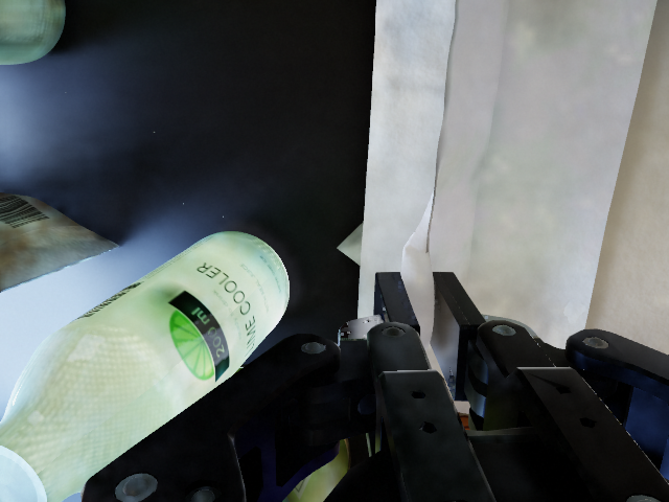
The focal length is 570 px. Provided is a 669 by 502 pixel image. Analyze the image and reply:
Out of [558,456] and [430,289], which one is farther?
[430,289]

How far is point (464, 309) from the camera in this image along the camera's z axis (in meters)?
0.145

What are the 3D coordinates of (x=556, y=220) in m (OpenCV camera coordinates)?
(0.076, -0.011, 0.194)

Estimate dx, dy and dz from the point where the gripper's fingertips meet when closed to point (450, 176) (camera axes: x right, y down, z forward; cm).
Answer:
(1.1, -3.9, 0.0)

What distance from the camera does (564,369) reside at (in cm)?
10.5

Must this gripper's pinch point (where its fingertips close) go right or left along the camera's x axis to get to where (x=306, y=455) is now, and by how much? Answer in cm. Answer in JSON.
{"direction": "left", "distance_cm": 3.0}

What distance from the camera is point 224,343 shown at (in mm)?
185

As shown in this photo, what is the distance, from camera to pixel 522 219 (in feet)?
0.645

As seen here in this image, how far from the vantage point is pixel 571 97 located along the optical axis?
0.592ft

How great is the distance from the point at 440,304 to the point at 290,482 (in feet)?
0.210

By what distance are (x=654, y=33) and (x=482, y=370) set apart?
12.3 centimetres

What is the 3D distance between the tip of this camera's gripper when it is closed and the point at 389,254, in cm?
4.8

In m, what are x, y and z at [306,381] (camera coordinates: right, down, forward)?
(-0.006, 0.026, 0.113)

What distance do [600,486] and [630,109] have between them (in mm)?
138

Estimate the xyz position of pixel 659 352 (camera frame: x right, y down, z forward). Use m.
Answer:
(0.068, 0.021, 0.119)

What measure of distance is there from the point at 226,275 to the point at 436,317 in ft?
0.262

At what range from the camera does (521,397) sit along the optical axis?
103 mm

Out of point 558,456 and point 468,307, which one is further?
point 468,307

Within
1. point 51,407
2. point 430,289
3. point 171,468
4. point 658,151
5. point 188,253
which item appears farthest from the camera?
point 188,253

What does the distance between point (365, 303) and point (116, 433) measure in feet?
0.362

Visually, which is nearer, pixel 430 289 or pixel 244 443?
pixel 244 443

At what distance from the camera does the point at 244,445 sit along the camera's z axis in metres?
0.099

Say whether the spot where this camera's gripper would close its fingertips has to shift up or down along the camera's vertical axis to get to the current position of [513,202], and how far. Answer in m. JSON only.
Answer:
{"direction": "up", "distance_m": 0.032}

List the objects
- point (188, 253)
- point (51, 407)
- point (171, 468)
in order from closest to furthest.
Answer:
point (171, 468) → point (51, 407) → point (188, 253)

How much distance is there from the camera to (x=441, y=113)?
0.645 feet

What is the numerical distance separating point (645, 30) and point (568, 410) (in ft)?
0.432

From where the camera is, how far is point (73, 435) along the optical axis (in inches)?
5.42
